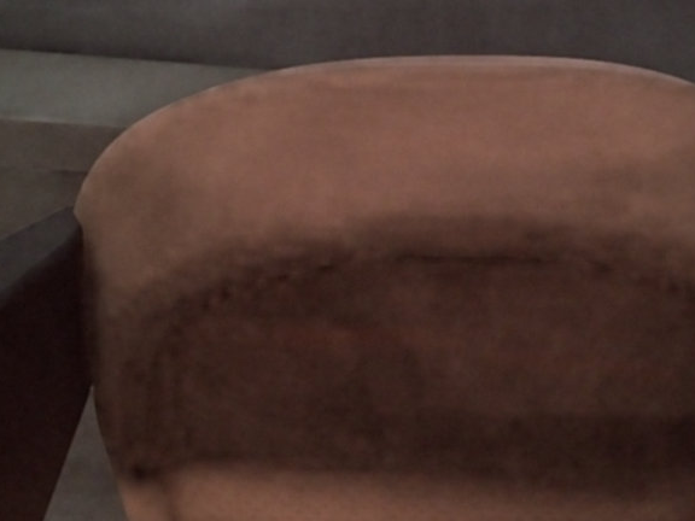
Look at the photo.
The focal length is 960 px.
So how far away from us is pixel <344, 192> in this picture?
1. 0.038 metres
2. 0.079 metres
2
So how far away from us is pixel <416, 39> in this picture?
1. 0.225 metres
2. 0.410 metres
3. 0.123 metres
3
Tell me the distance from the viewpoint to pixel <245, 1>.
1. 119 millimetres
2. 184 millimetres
1
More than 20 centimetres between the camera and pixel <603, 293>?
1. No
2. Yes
1
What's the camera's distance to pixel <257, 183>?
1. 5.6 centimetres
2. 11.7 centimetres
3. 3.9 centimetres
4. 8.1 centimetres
4
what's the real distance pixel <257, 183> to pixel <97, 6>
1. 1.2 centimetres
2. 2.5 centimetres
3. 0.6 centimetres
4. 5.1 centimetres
4
